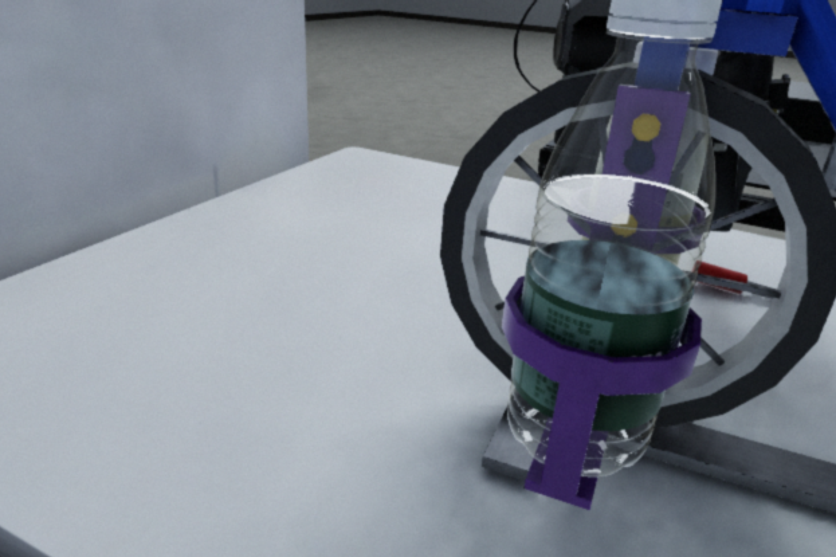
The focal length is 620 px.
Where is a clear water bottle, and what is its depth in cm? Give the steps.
Pixel: (619, 216)
Opposite edges: (550, 159), (715, 186)
Span in pixels = √((715 − 550)² + (186 − 159)²) = 167 px
True span ≈ 5.2 cm
Distance = focal length × true span ÷ span in pixels = 620 × 5.2 ÷ 167 = 19.3 cm
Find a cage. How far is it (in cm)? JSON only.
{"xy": [577, 396], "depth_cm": 21.7}
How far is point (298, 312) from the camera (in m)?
0.430
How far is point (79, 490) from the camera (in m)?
0.279
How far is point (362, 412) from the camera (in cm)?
33.9
